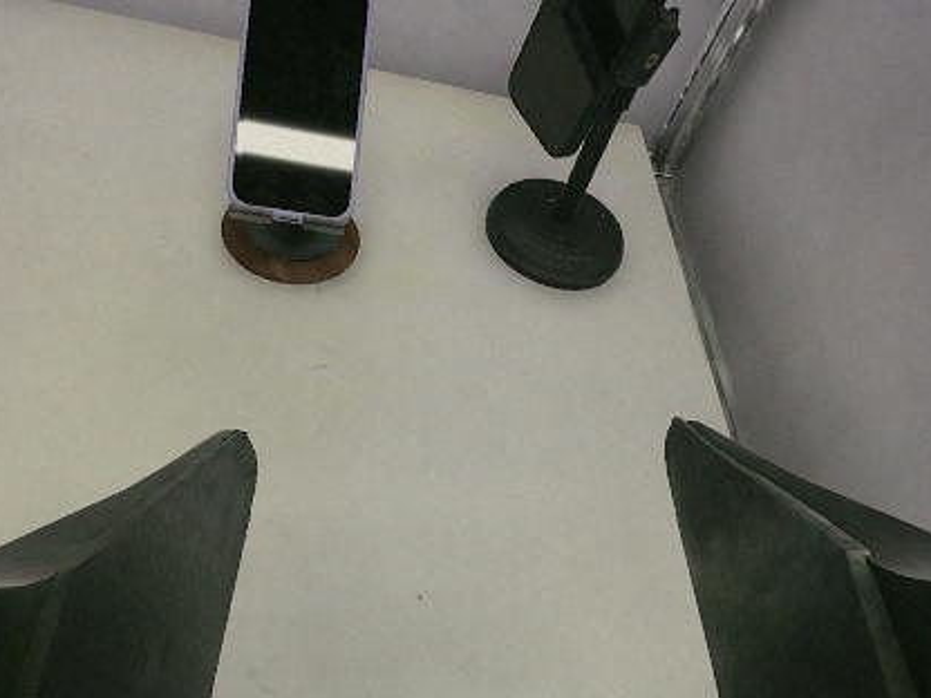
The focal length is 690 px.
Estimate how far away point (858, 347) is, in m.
0.446
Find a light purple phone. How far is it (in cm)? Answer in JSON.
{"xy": [292, 166], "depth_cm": 41.7}
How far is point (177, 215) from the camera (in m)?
0.477
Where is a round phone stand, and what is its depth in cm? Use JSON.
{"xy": [330, 253], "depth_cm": 47.7}
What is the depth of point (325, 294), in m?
0.469
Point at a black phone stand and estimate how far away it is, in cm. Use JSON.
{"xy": [542, 247], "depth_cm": 51.9}
